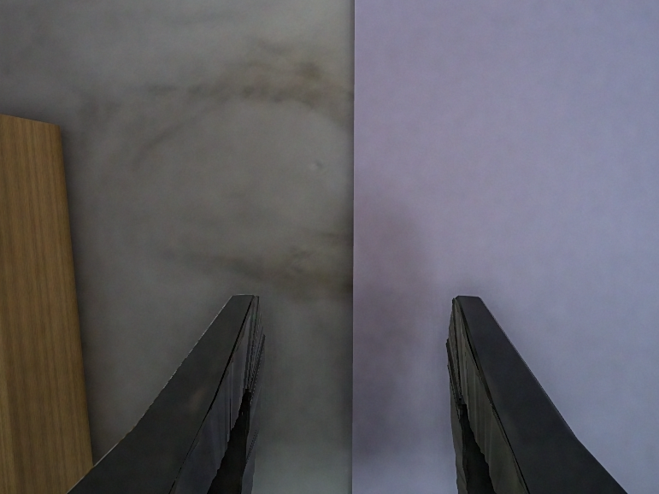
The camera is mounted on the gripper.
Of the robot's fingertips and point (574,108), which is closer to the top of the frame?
point (574,108)
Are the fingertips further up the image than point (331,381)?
yes
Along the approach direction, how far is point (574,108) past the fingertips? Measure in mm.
38 millimeters
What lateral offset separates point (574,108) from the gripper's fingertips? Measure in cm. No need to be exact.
right by 4 centimeters
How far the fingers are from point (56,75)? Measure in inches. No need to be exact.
3 inches
